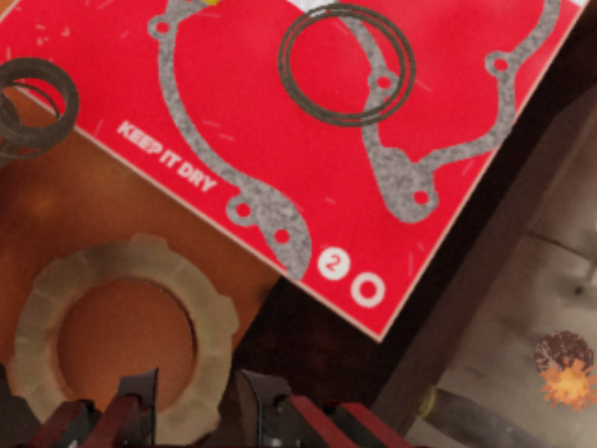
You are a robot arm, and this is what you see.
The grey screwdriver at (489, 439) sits 33.4 cm from the camera.
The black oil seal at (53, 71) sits 26.6 cm from the camera.
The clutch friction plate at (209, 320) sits 25.9 cm from the camera.
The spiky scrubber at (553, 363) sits 36.6 cm from the camera.
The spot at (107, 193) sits 27.1 cm from the camera.
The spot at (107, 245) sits 25.9 cm from the camera.
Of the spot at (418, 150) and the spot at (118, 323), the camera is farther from the spot at (418, 150).
